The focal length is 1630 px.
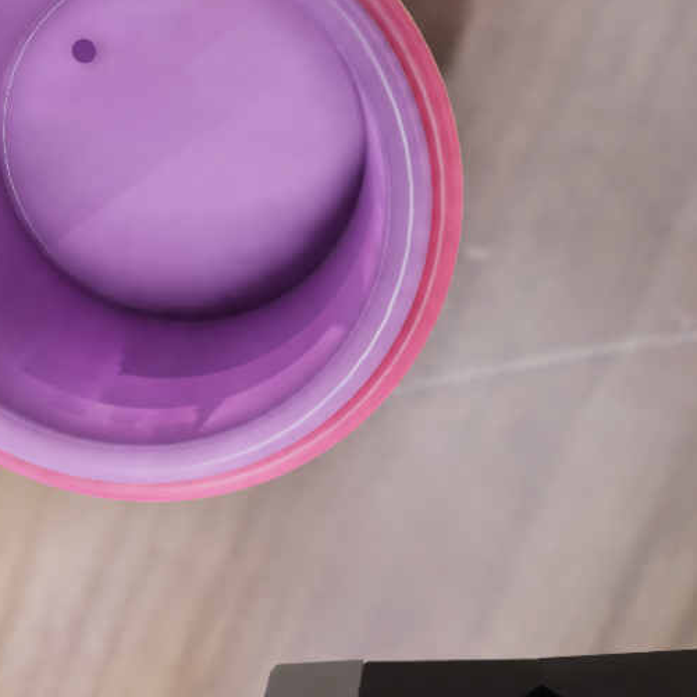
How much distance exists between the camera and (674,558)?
0.226 metres

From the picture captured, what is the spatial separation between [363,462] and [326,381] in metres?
0.055

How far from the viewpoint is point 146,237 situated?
0.204 m

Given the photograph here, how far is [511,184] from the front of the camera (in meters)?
0.212

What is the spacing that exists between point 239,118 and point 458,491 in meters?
0.062

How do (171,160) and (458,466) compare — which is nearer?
(171,160)

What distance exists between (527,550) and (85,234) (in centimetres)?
7.5

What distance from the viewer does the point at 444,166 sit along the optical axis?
16.6cm

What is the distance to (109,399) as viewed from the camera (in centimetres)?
18.5

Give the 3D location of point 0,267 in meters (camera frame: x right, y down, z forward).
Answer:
(-0.041, -0.010, 0.195)

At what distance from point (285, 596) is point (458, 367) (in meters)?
0.042

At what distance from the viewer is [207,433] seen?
176 millimetres

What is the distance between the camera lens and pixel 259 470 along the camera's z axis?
0.582 feet

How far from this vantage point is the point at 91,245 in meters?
0.205

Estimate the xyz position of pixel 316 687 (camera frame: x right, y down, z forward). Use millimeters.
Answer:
(-2, 18, 86)

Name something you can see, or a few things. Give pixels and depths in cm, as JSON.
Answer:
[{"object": "purple container", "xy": [70, 174], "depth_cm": 20.2}]
